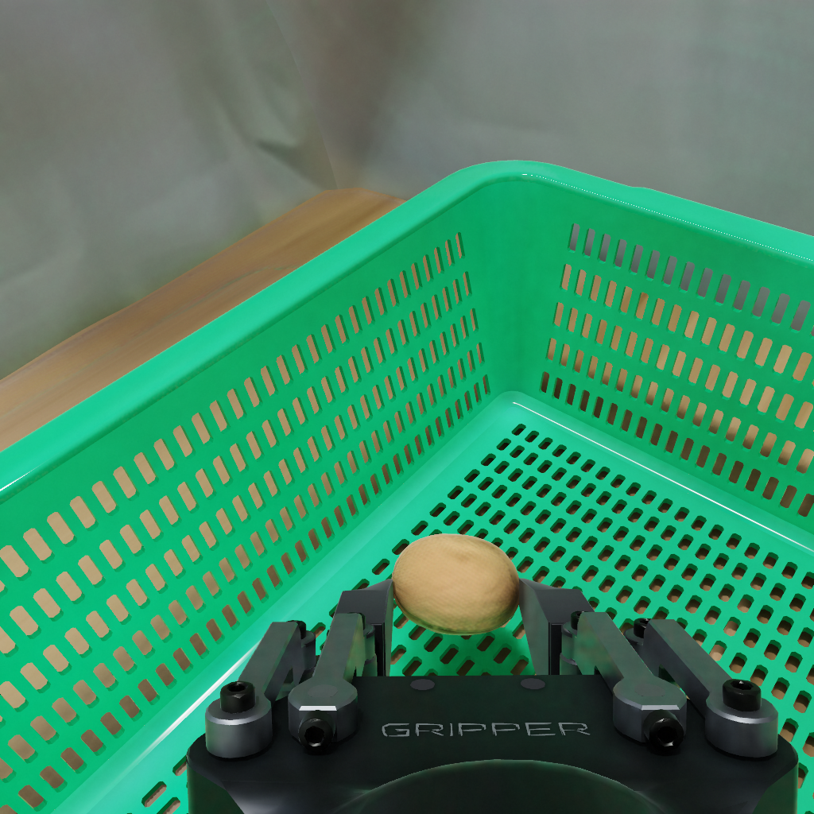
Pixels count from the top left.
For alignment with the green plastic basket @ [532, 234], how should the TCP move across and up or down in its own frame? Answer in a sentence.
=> Move 3.5 cm right and 12.0 cm up.
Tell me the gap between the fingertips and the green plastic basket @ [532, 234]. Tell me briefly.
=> 15.1 cm in a straight line.
